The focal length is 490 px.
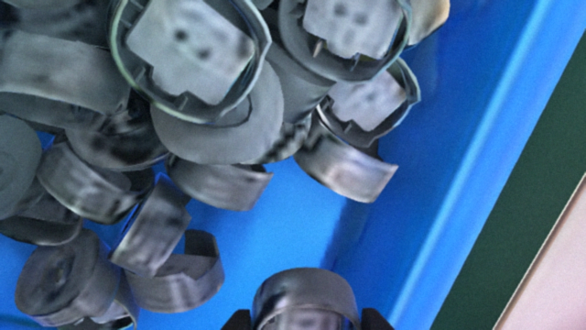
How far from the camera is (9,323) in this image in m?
0.167

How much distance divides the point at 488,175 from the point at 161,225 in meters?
0.084

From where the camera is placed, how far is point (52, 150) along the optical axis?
0.399 feet

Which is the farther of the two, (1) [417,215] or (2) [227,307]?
(2) [227,307]

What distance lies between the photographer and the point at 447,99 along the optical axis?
126mm

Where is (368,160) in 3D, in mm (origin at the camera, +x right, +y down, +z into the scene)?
(19, -1, 123)

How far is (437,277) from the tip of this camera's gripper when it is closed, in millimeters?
42

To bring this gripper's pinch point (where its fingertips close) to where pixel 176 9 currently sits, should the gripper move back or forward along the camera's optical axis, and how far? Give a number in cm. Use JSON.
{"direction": "back", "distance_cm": 2.4}

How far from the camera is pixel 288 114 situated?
114 mm

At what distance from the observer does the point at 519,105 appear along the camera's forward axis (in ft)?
0.373

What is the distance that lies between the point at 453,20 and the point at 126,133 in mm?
88

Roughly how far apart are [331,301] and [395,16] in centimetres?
6.1

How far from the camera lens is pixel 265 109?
0.104m

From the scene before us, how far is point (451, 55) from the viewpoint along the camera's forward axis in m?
0.127

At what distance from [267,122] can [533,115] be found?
6.3 centimetres

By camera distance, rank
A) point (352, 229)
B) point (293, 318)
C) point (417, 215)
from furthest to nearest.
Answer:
point (352, 229)
point (417, 215)
point (293, 318)

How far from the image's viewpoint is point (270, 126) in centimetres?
10.4

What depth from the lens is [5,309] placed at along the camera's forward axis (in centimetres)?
16.6

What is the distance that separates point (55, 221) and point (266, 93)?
87mm

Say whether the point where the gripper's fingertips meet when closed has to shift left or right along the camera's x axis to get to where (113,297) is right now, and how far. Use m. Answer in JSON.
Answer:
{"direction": "left", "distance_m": 0.056}

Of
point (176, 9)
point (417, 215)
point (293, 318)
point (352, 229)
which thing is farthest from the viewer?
point (352, 229)

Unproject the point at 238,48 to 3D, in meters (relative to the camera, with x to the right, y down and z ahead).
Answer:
(-0.011, -0.023, 0.094)

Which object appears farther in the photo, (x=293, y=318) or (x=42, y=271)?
(x=42, y=271)

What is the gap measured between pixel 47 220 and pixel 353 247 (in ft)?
0.314

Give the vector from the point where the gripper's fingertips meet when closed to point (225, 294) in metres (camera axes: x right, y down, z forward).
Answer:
(-0.026, 0.007, 0.056)

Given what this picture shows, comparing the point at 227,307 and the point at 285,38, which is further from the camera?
the point at 227,307

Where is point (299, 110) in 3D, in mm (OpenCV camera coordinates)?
(2, -13, 114)
